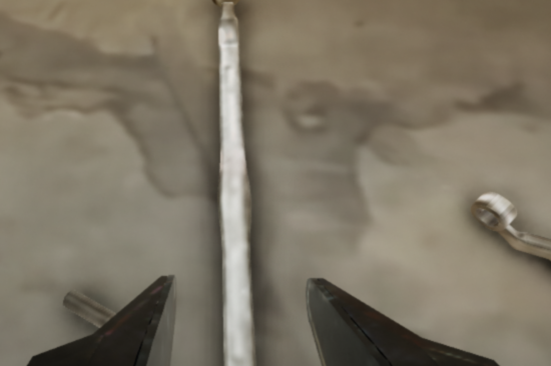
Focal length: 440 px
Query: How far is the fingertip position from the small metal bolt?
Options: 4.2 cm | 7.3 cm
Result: 7.3 cm
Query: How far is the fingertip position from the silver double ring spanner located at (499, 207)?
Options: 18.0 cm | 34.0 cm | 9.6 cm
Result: 9.6 cm
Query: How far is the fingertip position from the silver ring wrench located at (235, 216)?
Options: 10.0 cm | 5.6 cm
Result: 5.6 cm
